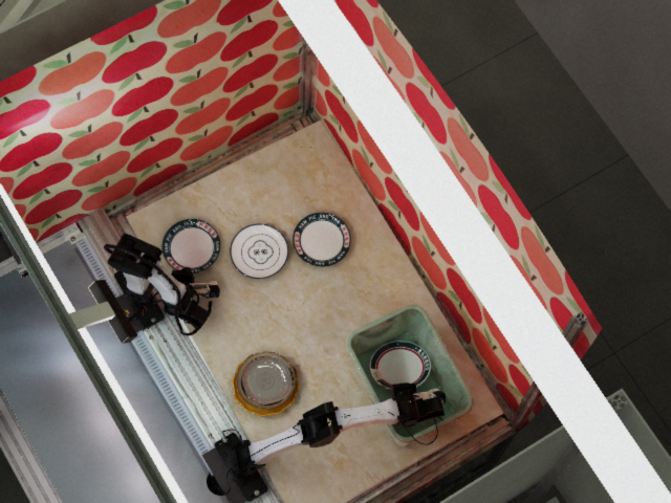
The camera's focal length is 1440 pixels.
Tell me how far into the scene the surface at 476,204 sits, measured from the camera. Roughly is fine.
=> 3.7 m
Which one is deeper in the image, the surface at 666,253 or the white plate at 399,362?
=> The surface at 666,253
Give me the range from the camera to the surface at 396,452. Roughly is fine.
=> 4.2 m
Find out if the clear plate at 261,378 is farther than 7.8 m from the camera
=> Nope
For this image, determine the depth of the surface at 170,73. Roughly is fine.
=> 3.9 m
